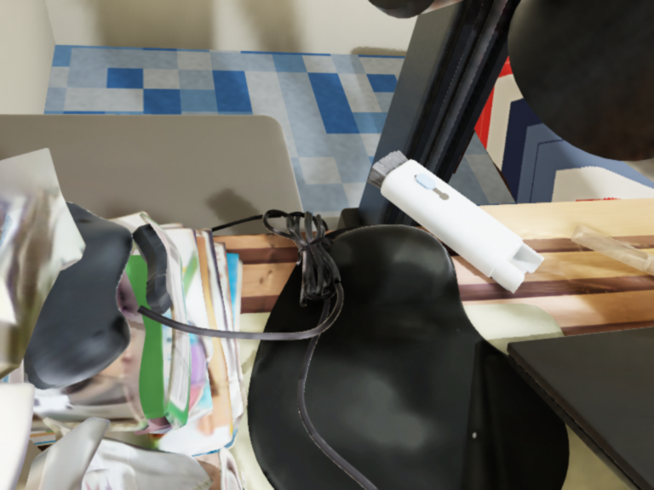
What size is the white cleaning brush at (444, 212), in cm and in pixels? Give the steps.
True size: about 13.7 cm
Edge pixels: (377, 162), (525, 272)
Size in pixels = sqrt((525 - 377)^2 + (272 - 162)^2) = 184 px
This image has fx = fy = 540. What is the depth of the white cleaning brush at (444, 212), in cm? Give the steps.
Depth = focal length * true size / size in pixels = 540 * 13.7 / 184 = 40.2 cm
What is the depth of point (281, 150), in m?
0.73
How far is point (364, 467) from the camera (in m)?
0.29
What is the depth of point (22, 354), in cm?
12.1
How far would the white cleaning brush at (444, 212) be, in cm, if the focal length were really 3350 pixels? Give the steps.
Depth = focal length * true size / size in pixels = 3350 * 13.7 / 184 = 249.4 cm
